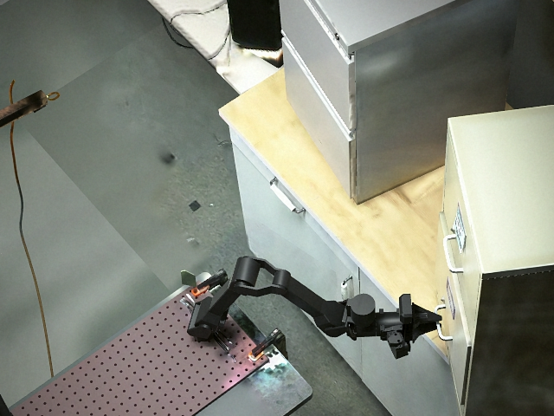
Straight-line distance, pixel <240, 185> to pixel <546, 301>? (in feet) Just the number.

5.2

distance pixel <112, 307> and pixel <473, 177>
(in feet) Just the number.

6.8

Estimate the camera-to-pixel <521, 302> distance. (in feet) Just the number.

9.4

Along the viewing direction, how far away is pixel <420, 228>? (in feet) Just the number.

12.1

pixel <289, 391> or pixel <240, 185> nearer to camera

pixel <289, 391>

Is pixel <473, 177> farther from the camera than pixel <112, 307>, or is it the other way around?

pixel <112, 307>

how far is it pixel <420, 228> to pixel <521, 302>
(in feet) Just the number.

2.8

